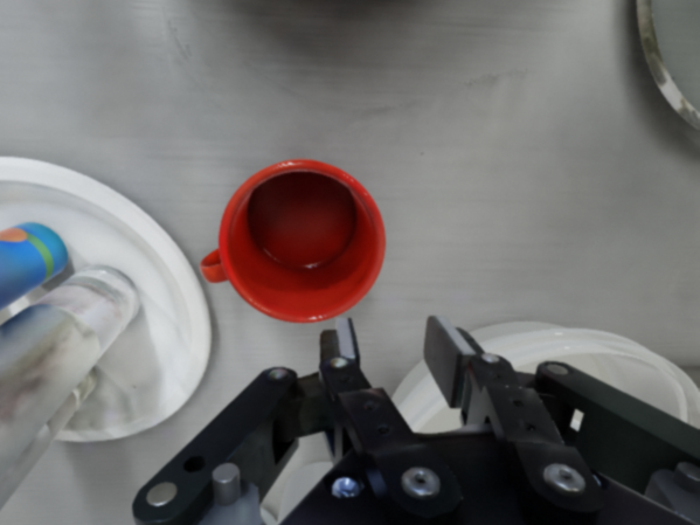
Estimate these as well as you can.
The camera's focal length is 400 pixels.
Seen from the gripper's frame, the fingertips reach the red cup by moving 0.045 m left, 0.022 m up and 0.141 m forward.
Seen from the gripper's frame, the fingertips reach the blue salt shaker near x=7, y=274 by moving 0.206 m left, 0.008 m up and 0.073 m forward.
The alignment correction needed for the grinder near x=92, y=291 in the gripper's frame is 0.175 m left and 0.011 m down.
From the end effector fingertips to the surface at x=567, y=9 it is 0.241 m.
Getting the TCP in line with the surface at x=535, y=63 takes 0.112 m right and 0.124 m up.
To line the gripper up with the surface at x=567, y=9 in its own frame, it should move 0.125 m right and 0.152 m up.
